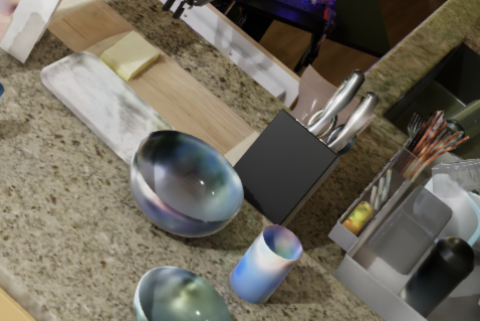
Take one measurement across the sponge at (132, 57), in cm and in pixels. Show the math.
Physical size: about 7.1 cm
Opposite edges: (116, 43), (144, 68)
Size in pixels = sqrt((144 - 116)^2 + (68 - 43)^2) = 38 px
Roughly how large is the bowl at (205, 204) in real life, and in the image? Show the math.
Physical size: about 19.7 cm
Opposite edges: (139, 140), (224, 226)
Size in pixels = sqrt((224 - 139)^2 + (226 - 140)^2) = 121 px
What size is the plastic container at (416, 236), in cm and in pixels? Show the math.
Physical size: about 15.3 cm
Opposite edges: (385, 261), (437, 197)
Size in pixels = sqrt((437 - 385)^2 + (261 - 197)^2) = 82 px
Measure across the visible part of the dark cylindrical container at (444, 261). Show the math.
Physical size: about 7.0 cm
Opposite edges: (423, 261), (455, 288)
Size in pixels = sqrt((455 - 423)^2 + (288 - 261)^2) = 42 px
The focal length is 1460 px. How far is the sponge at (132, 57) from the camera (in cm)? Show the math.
Depth = focal length * physical size / size in pixels = 1460 * 7.1 / 38 = 272.8 cm
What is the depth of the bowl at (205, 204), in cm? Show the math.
Depth = focal length * physical size / size in pixels = 1460 * 19.7 / 121 = 237.7 cm
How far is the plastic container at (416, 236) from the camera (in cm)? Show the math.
Depth = focal length * physical size / size in pixels = 1460 * 15.3 / 82 = 272.4 cm
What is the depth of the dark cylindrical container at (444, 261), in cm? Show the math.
Depth = focal length * physical size / size in pixels = 1460 * 7.0 / 42 = 243.3 cm
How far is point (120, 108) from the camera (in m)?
2.512
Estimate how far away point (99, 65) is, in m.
2.569
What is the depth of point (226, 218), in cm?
230.2
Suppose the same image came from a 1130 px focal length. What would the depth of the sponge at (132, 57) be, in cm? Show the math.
Depth = focal length * physical size / size in pixels = 1130 * 7.1 / 38 = 211.1 cm
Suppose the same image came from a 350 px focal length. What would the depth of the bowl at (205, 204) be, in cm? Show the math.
Depth = focal length * physical size / size in pixels = 350 * 19.7 / 121 = 57.0 cm
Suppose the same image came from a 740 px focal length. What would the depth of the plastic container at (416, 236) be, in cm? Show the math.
Depth = focal length * physical size / size in pixels = 740 * 15.3 / 82 = 138.1 cm
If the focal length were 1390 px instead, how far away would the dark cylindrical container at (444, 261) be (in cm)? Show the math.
Depth = focal length * physical size / size in pixels = 1390 * 7.0 / 42 = 231.7 cm
